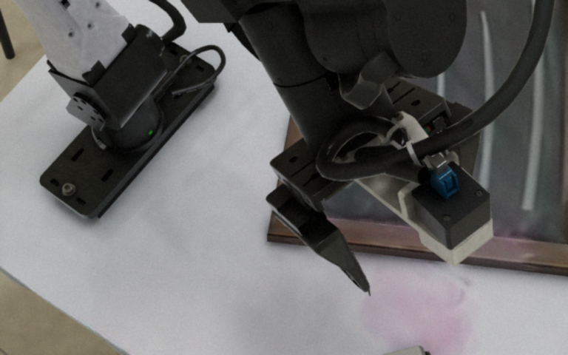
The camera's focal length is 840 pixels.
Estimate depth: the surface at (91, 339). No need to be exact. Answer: Depth: 153 cm.
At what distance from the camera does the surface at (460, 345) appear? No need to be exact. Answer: 73 cm, roughly.
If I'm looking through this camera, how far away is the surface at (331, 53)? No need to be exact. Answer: The camera is 42 cm from the surface at (331, 53).
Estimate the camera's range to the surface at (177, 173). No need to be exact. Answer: About 83 cm.
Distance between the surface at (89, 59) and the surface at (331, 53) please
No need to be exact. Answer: Around 31 cm, point to point.
